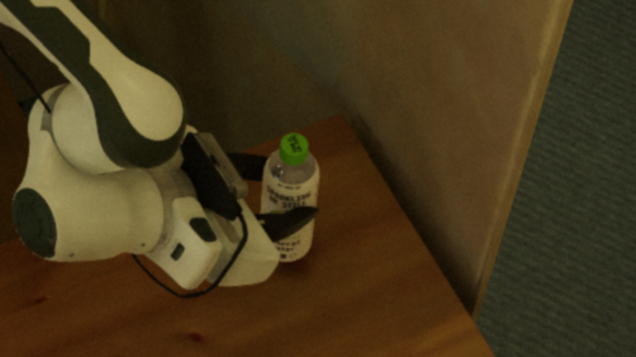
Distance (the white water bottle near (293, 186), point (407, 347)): 0.24 m
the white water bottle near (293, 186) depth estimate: 1.90 m
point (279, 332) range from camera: 2.00 m
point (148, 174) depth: 1.80 m
